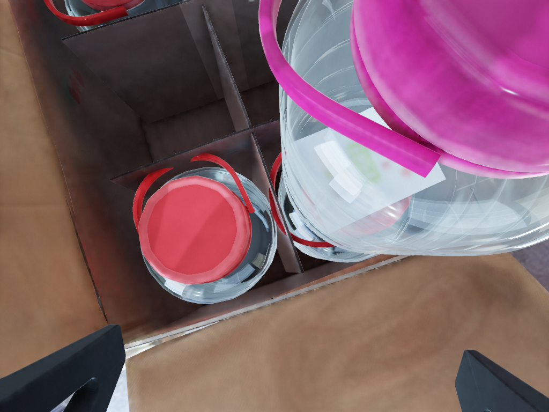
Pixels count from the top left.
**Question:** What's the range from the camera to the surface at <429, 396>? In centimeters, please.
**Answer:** approx. 25.4 centimeters

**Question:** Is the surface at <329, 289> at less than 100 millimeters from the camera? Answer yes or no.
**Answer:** no

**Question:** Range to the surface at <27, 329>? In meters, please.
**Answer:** approx. 0.262 meters

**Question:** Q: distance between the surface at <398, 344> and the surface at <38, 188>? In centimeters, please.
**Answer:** approx. 33.5 centimeters

